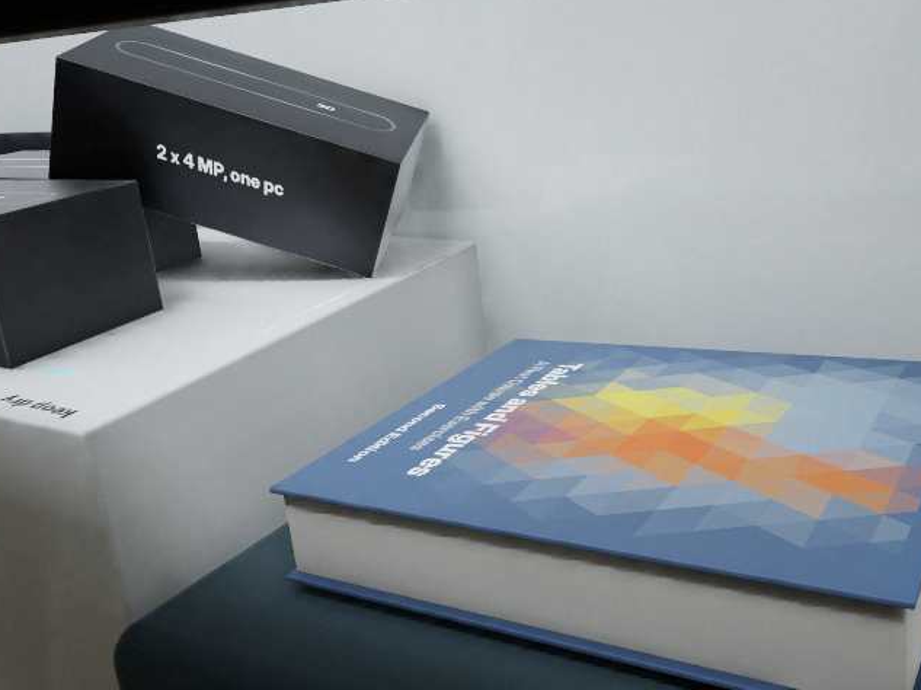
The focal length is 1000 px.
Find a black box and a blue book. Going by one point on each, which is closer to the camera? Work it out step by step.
Black box: at (192, 93), depth ≈ 55.8 cm
Blue book: at (832, 481), depth ≈ 34.2 cm
Depths: 34.2 < 55.8
Answer: blue book
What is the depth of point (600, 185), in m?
0.586
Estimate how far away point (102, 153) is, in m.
0.577
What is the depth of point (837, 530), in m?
0.309
